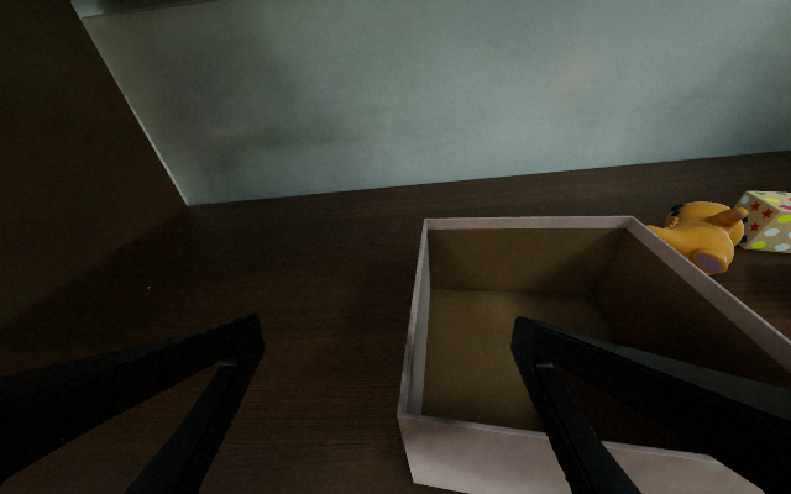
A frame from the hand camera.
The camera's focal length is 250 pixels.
I need the approach-axis distance from the fingertips to the spot at (696, 226). Report lengths in mm.
Answer:
Around 186 millimeters forward.
wrist view, how much up or down to line the jaws with the spot at (764, 366), in mm?
Answer:
Just 39 millimeters down.
Robot, is the spot at (328, 319) under 100 millimeters from your finger tips?
Answer:
nope
What side-to-side motion aligns the claw with the spot at (696, 226), in mm?
Answer:
Best guess: 329 millimeters right.
Estimate the camera's range to the spot at (764, 366). Report lengths in mm.
Answer:
It's 129 millimeters away.
